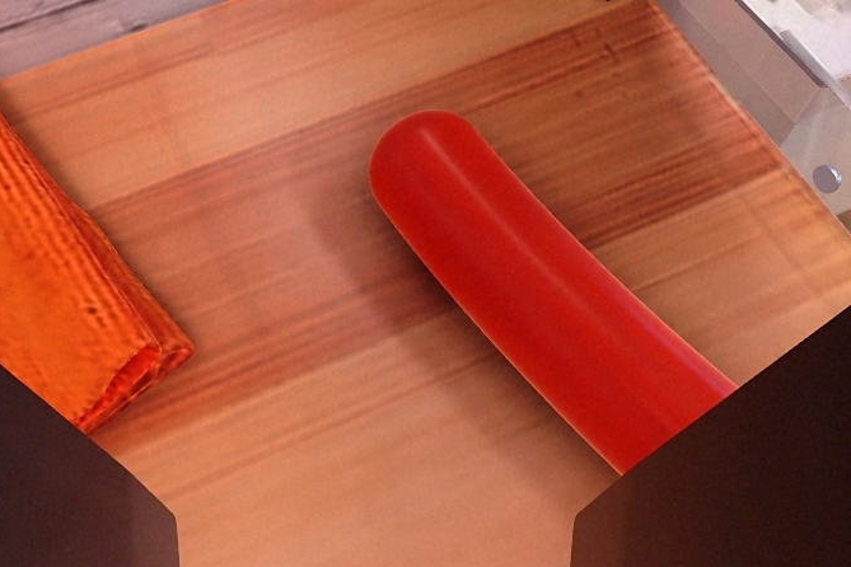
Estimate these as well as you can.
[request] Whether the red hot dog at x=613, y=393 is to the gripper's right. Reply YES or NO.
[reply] YES
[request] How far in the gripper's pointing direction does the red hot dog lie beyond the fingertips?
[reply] 5.6 cm
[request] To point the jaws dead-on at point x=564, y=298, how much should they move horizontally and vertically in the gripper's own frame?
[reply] Right 3.5 cm and up 1.1 cm
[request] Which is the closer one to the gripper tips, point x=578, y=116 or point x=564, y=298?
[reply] Point x=564, y=298
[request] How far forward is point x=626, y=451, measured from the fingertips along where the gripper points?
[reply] 5.4 cm
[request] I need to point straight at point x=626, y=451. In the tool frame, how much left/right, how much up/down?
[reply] Right 4.5 cm and down 1.4 cm
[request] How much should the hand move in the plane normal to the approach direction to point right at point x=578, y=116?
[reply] Right 5.1 cm and up 4.0 cm
